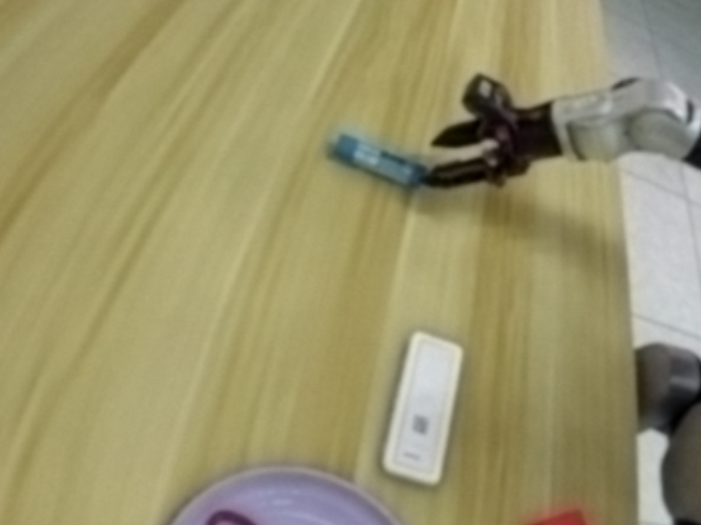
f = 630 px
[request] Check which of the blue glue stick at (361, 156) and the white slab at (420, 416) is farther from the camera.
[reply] The blue glue stick
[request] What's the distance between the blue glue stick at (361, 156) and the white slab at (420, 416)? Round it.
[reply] 0.27 meters
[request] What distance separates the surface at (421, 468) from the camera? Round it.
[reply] 0.47 meters
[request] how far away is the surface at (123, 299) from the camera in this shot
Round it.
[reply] 0.51 meters
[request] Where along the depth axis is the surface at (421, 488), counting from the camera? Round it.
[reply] 0.47 meters
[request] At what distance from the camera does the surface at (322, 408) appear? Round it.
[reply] 0.49 meters
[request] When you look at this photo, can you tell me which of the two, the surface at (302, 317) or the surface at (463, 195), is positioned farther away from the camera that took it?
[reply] The surface at (463, 195)
